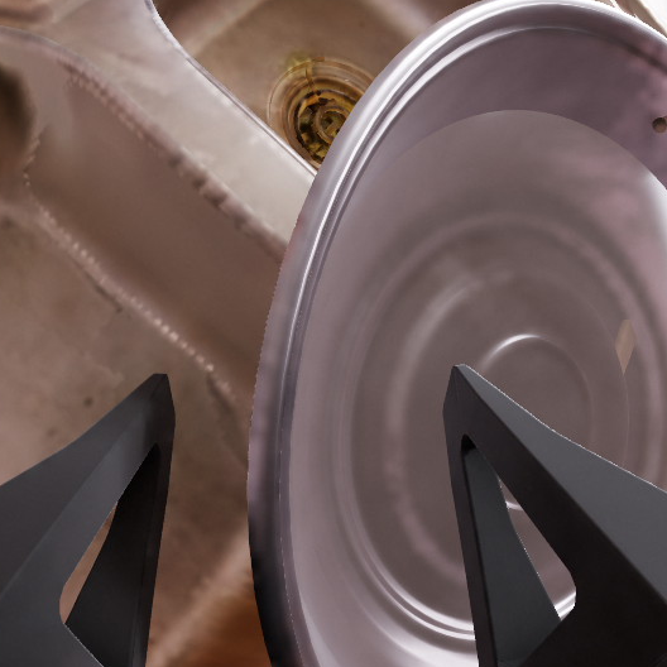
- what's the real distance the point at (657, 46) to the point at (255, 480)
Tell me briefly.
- About 19.7 centimeters.
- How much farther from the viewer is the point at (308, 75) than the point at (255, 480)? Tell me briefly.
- Something like 30.1 centimeters.
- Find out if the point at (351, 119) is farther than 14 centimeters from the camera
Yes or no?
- No
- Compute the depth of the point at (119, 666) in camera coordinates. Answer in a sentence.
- It's roughly 8.4 centimeters from the lens.
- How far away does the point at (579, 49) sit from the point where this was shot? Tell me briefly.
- Estimated at 15.6 centimeters.
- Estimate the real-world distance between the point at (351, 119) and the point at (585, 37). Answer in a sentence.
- They're about 11.1 centimeters apart.
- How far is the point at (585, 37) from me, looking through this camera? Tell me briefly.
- About 15.0 centimeters.
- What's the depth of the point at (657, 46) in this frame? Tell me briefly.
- Estimated at 15.9 centimeters.
